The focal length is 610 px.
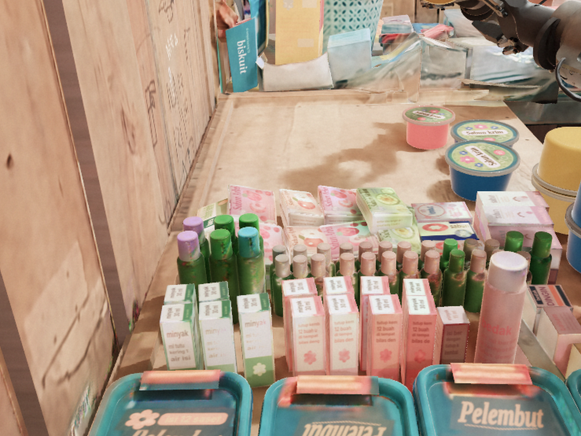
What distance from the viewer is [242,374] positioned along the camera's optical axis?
2.125ft

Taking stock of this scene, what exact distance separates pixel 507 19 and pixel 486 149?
0.854 feet

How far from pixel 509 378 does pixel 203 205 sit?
1.904 feet

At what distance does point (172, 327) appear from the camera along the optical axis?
1.881ft

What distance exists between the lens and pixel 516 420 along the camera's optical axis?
497mm

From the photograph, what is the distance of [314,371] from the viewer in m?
0.605

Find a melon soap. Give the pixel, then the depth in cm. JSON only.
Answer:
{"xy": [380, 216], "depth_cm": 77.6}

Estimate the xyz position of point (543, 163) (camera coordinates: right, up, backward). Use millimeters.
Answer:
(357, 78, -855)

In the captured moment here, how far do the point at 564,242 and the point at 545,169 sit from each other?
0.105 metres

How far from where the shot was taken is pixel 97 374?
2.128 ft

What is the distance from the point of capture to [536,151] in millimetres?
1112

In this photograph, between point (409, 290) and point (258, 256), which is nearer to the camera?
point (409, 290)

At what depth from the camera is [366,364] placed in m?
0.635

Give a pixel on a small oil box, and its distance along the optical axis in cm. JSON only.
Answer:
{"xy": [173, 327], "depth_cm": 57.3}

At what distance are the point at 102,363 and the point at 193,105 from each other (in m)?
0.647

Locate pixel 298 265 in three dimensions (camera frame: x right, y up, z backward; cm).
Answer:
(0.9, -5.3, -69.1)

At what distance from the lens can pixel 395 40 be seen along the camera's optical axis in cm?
148.1
